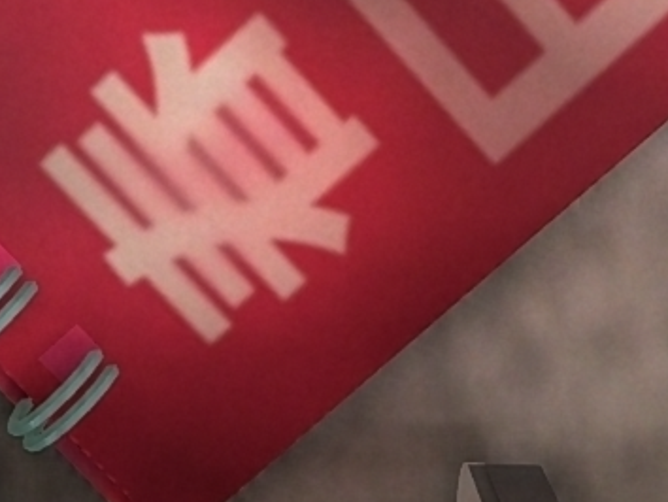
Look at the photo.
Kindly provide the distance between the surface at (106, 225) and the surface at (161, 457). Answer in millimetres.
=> Around 22 millimetres.
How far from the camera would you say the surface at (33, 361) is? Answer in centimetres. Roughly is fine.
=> It's about 15 centimetres away.
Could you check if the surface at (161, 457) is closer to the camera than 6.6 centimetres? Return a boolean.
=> false
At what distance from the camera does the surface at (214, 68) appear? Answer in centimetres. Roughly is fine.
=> It's 14 centimetres away.
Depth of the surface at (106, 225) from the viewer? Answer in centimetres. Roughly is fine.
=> Somewhere near 14 centimetres.
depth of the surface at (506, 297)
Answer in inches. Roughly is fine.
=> 6 inches, roughly.
